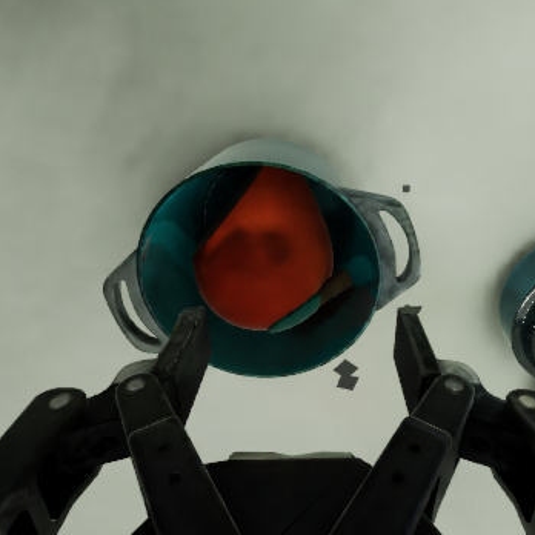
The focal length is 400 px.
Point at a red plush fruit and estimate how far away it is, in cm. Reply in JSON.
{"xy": [263, 254], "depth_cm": 19.4}
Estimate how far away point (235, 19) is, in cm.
21.2
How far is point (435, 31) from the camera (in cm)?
21.7
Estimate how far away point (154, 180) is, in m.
0.248
